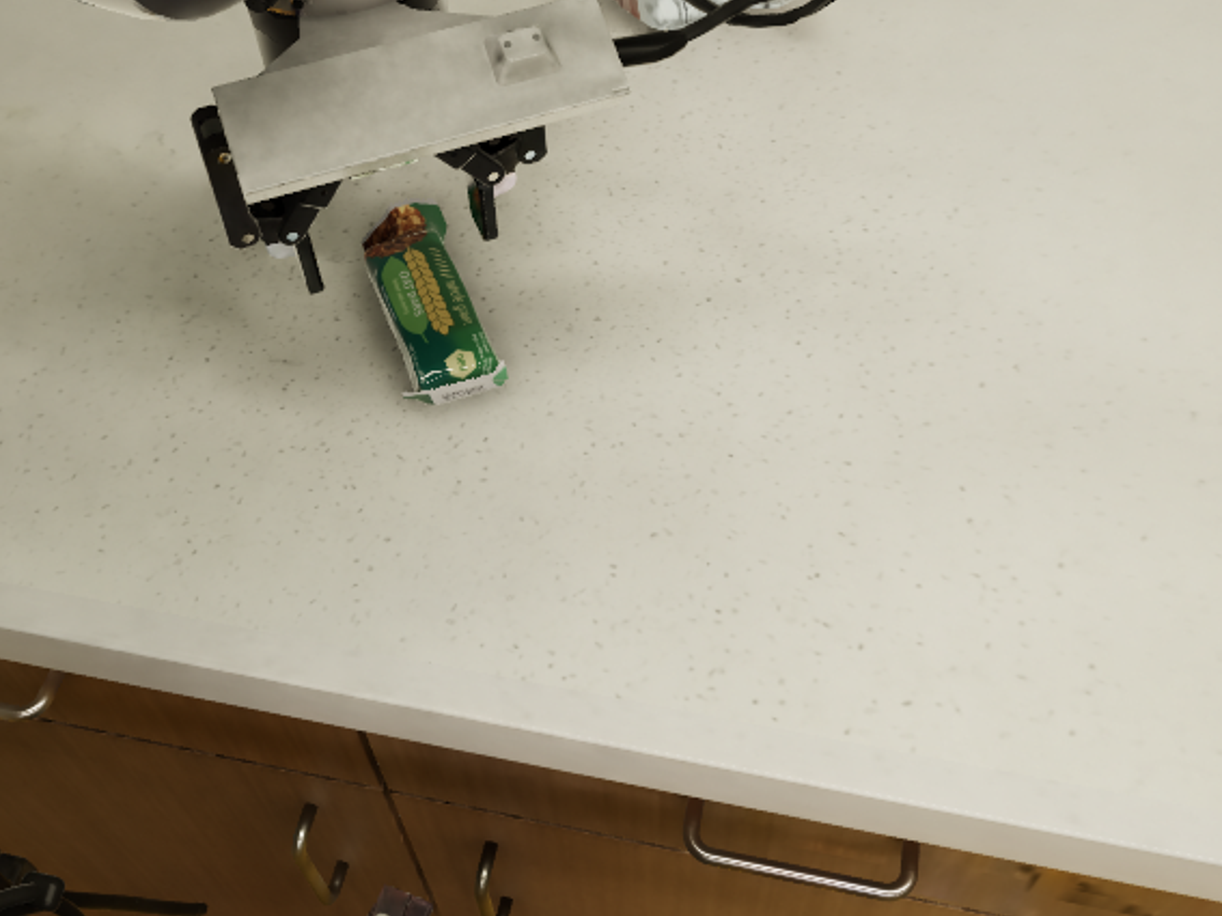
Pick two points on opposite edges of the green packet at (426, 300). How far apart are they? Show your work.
Actual span ≈ 4.3 cm
Edge pixels: (383, 313), (465, 289)
Span in pixels = √((465 − 383)² + (313 − 289)²) = 85 px
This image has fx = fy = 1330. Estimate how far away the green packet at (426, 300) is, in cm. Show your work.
Depth = focal length × actual span ÷ span in pixels = 1330 × 4.3 ÷ 85 = 67.3 cm
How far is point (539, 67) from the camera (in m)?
0.442
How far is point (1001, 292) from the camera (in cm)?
66.4
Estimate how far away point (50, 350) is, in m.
0.665
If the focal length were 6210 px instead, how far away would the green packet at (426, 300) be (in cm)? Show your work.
Depth = focal length × actual span ÷ span in pixels = 6210 × 4.3 ÷ 85 = 314.2 cm
